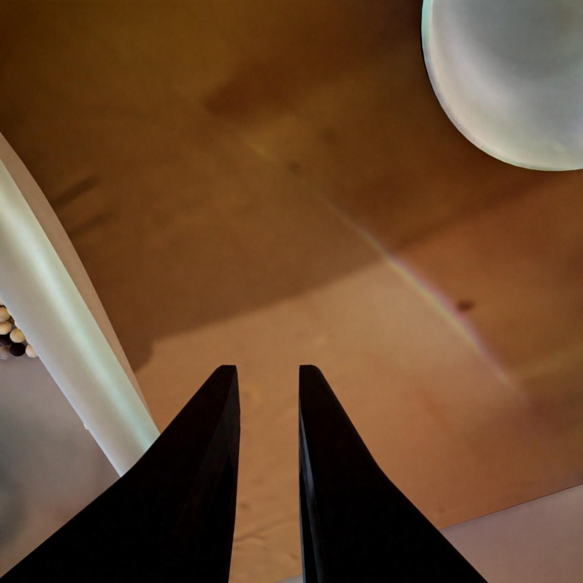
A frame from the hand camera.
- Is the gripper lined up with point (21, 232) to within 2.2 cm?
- no
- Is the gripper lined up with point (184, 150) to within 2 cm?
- no
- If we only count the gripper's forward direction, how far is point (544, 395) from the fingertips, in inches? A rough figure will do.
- 7 in
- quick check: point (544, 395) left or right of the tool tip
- right
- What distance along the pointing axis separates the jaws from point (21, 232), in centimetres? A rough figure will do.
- 3 cm
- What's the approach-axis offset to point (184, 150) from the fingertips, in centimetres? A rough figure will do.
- 13 cm
